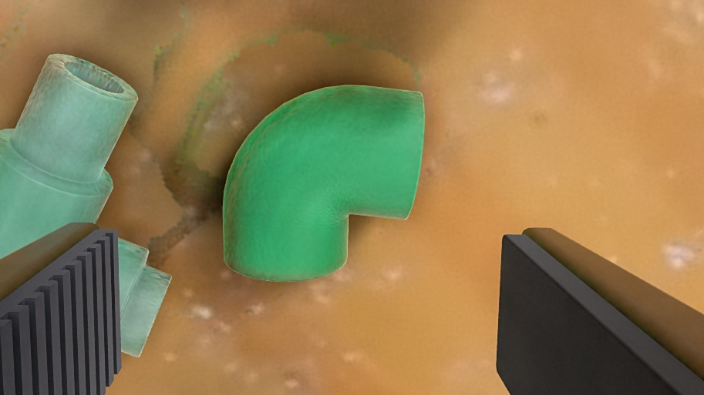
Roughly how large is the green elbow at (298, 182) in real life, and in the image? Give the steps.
Real size: about 3.9 cm
Endpoints: (226, 178), (417, 189)
Apparent size = sqrt((417 - 226)^2 + (189 - 178)^2) = 191 px
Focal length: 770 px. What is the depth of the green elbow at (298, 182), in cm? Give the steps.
Depth = focal length * real size / apparent size = 770 * 3.9 / 191 = 15.7 cm
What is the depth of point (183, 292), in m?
0.190
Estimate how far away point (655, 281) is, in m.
0.189
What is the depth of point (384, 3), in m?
0.170
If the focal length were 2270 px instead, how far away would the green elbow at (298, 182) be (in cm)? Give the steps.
Depth = focal length * real size / apparent size = 2270 * 3.9 / 191 = 46.4 cm
